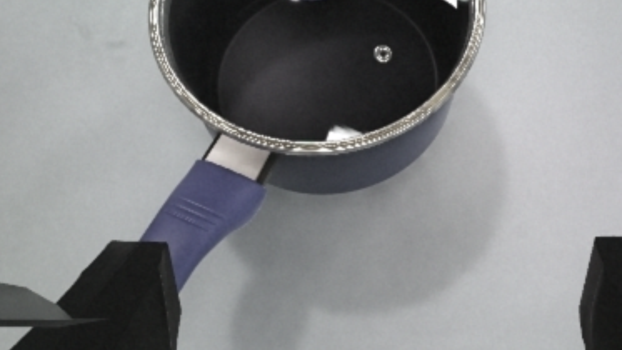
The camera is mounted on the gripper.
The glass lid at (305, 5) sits 300 mm from the camera.
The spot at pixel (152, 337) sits 122 mm from the camera.
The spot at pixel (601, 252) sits 122 mm from the camera.
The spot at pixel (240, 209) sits 292 mm from the camera.
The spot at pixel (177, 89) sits 307 mm from the camera.
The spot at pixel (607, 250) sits 123 mm from the camera.
